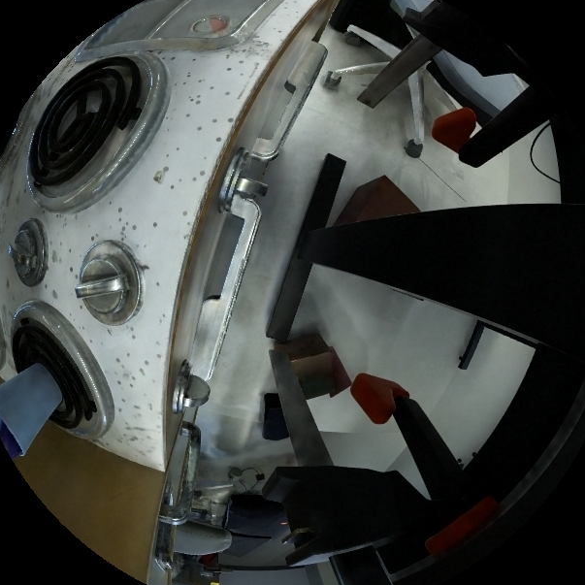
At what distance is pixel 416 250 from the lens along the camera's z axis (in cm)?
17.9

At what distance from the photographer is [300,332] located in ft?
2.448

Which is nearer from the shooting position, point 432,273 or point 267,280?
point 432,273

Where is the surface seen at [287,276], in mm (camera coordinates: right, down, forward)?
(-14, -46, 632)

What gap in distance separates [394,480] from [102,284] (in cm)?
17.5

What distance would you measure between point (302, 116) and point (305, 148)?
128 millimetres

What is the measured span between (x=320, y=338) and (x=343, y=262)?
17.38 inches

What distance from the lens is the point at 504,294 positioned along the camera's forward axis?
0.295 feet

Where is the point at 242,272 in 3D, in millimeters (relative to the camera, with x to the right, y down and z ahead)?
(-58, -23, 253)

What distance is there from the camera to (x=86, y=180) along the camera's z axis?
0.279 feet

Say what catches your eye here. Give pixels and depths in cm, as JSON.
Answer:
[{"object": "stove knob", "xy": [107, 275], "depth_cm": 9.7}, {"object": "blue cup", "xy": [56, 389], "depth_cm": 9.3}]

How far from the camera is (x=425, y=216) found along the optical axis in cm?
17.5

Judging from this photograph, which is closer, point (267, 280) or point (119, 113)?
point (119, 113)

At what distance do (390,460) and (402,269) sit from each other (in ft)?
4.851

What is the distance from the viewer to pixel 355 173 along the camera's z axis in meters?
0.665

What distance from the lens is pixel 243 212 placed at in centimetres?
23.5

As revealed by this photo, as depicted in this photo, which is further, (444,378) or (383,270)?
(444,378)

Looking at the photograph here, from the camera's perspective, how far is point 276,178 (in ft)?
2.060
